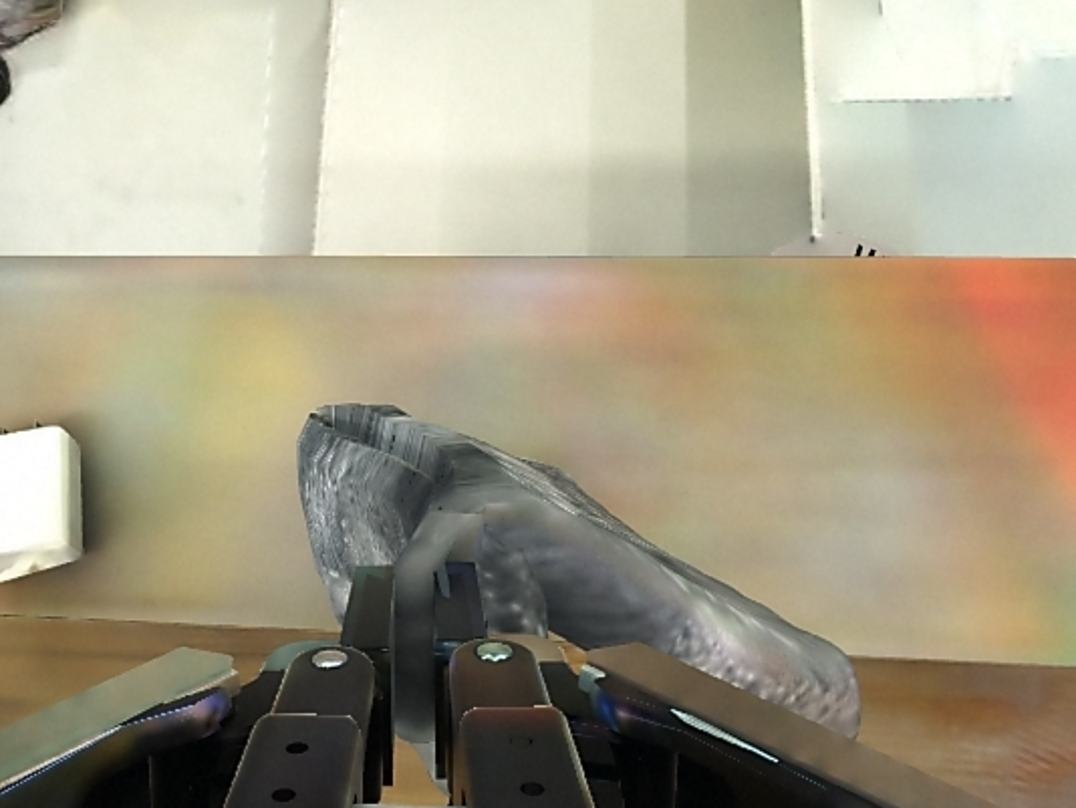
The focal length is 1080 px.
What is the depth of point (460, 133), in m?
1.353
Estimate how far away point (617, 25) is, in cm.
136.4
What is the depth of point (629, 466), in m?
0.398
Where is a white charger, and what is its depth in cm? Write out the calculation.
Pixel: (39, 508)
Edge pixels: (23, 431), (23, 573)
Size in the image = 573 − 431 = 142 px
Actual size ≈ 5.2 cm
Distance from the camera = focal length × actual size / size in the image = 1080 × 5.2 / 142 = 39.5 cm
